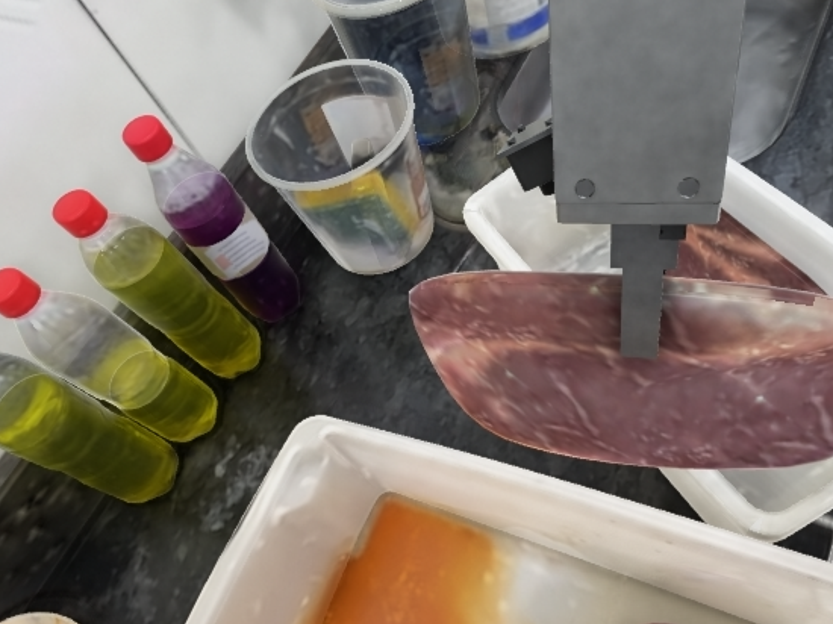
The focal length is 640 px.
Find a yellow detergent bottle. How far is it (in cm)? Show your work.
Position in the image: (61, 429)
Edge pixels: (43, 466), (76, 387)
Apparent span = sqrt((76 - 43)**2 + (466 - 387)**2) = 86 px
Physical span ~ 6.2 cm
Depth = focal length * physical span / apparent span = 640 * 6.2 / 86 = 46.1 cm
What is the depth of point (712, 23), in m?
0.14
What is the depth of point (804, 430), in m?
0.28
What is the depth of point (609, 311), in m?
0.27
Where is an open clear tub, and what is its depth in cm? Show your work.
Position in the image: (364, 203)
Edge pixels: (289, 80), (429, 234)
Apparent span = sqrt((429 - 289)**2 + (234 - 80)**2) = 208 px
Physical span ~ 18.7 cm
Depth = focal length * physical span / apparent span = 640 * 18.7 / 208 = 57.5 cm
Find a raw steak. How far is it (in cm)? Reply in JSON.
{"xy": [739, 379], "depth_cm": 26.8}
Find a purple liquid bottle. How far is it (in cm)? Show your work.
Position in the image: (223, 249)
Edge pixels: (197, 256), (250, 210)
Apparent span = sqrt((250 - 197)**2 + (256 - 210)**2) = 70 px
Physical span ~ 5.9 cm
Depth = focal length * physical span / apparent span = 640 * 5.9 / 70 = 53.9 cm
